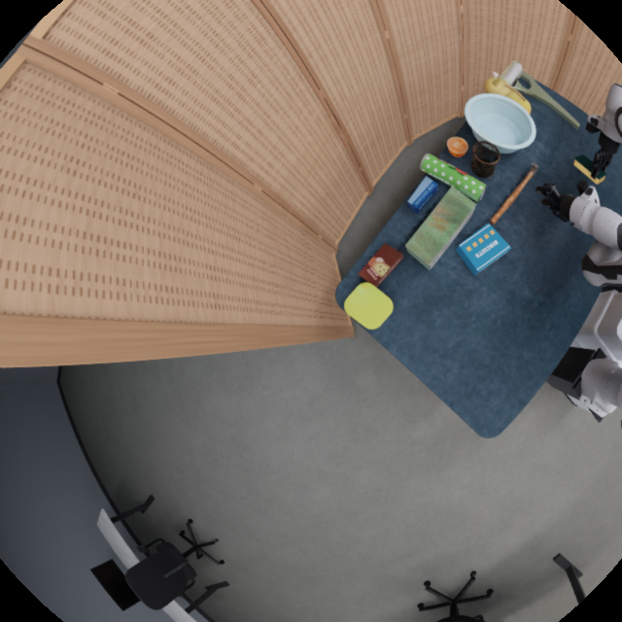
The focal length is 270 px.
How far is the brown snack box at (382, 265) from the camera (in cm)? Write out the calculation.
True span ≈ 7.7 cm
Opposite edges: (372, 256), (390, 272)
Span in the image = sqrt((390 - 372)^2 + (272 - 256)^2) = 24 px
Depth = focal length * true span / span in the image = 270 * 7.7 / 24 = 86.6 cm
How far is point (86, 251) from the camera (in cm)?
31.1
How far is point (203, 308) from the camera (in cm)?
54.3
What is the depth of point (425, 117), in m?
1.318
